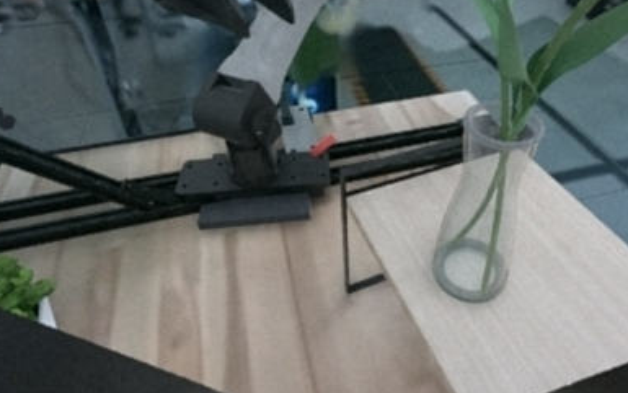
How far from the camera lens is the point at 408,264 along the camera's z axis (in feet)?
1.18

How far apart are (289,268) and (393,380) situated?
0.578ft

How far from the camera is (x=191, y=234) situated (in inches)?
23.94

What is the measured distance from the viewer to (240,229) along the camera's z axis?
0.61 m

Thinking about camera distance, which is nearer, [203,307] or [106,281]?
[203,307]

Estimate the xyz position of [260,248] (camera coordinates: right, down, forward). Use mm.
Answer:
(-62, 61, 581)

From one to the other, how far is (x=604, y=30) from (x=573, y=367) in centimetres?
23.0

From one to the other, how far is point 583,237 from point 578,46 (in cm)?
24.6

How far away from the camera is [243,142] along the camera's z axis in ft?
1.74

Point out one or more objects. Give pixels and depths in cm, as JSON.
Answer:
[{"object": "clear glass vase", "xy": [490, 198], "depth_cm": 26.7}]

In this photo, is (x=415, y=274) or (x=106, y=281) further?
(x=106, y=281)

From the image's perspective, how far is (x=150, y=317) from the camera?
1.730ft

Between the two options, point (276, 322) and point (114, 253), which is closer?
point (276, 322)

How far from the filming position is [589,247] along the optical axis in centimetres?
35.4

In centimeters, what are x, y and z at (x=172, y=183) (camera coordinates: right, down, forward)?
(-18.9, -2.1, 65.9)

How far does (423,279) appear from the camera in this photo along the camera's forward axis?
349 millimetres

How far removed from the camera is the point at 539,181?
0.41 m

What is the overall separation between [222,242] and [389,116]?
35.5 cm
